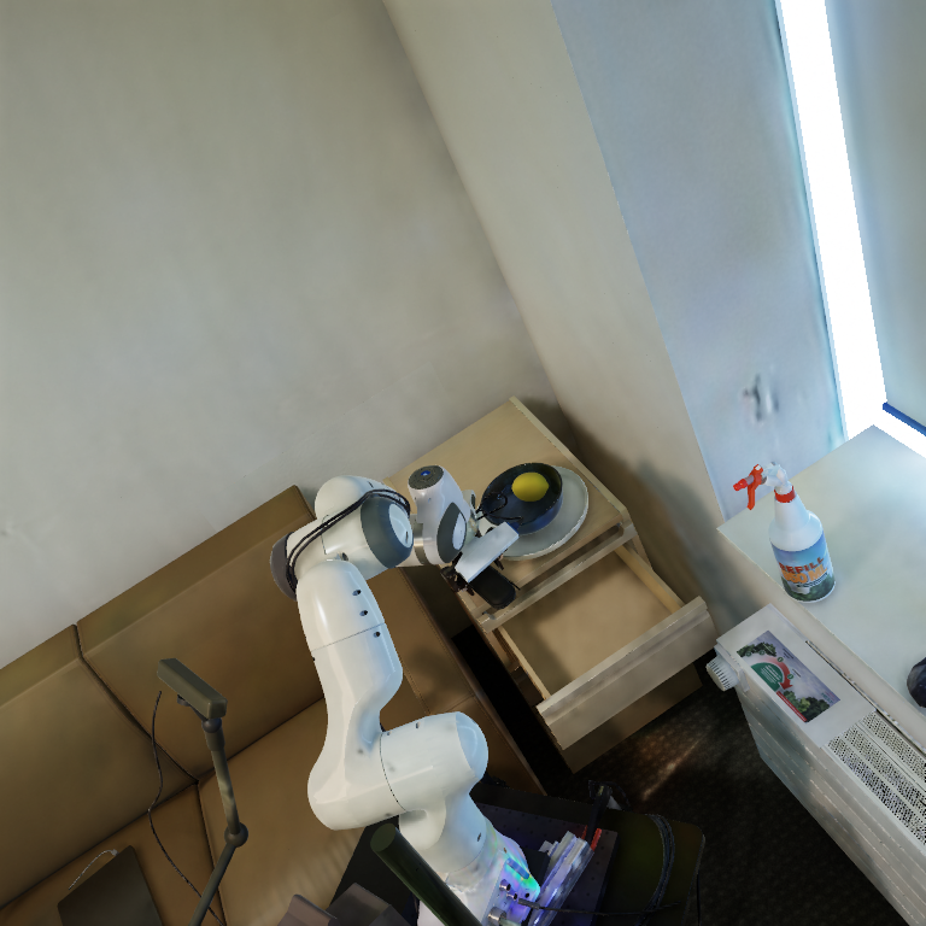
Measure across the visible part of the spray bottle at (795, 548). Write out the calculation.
Physical size ≈ 8.5 cm
Endpoints: (774, 554), (825, 541)
Size in pixels = sqrt((825 - 774)^2 + (554 - 541)^2) = 53 px
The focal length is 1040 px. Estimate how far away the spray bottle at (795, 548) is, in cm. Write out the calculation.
Depth = focal length * physical size / size in pixels = 1040 * 8.5 / 53 = 166.8 cm
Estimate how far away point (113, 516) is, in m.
2.361
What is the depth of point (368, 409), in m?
2.492
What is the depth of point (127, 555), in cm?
242.4
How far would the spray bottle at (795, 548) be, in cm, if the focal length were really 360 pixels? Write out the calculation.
Depth = focal length * physical size / size in pixels = 360 * 8.5 / 53 = 57.7 cm
